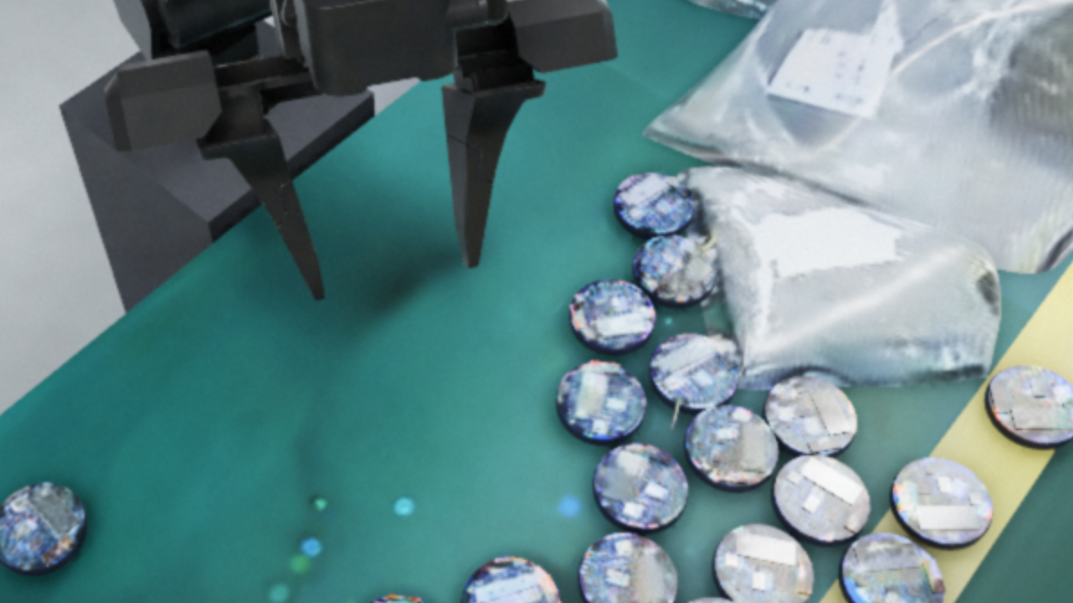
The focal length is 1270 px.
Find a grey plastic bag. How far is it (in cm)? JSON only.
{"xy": [784, 308], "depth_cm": 67.0}
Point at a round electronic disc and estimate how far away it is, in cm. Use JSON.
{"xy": [29, 542], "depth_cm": 60.1}
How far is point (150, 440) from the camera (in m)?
0.646
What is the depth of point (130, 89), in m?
0.443
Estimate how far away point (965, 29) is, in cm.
68.6
